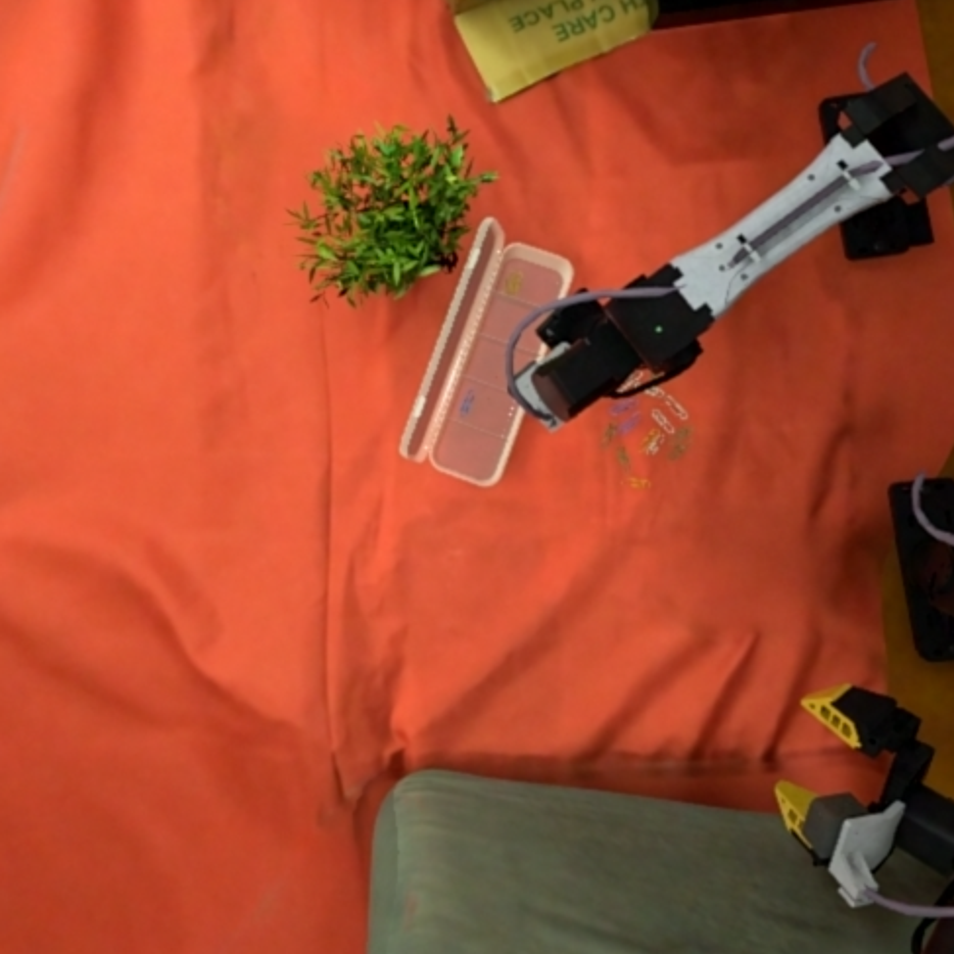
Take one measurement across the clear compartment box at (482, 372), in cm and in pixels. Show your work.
Real span ≈ 28.9 cm
Edge pixels: (446, 471), (529, 247)
Span in the image = √((529 − 446)² + (471 − 247)²) = 239 px
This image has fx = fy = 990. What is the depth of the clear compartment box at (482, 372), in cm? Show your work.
Distance from the camera = focal length × real span ÷ span in the image = 990 × 28.9 ÷ 239 = 119.7 cm
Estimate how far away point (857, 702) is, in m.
0.836
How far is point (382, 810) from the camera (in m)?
1.064
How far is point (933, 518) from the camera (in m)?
1.110
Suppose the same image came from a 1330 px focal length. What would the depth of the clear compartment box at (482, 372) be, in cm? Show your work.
Distance from the camera = focal length × real span ÷ span in the image = 1330 × 28.9 ÷ 239 = 160.8 cm
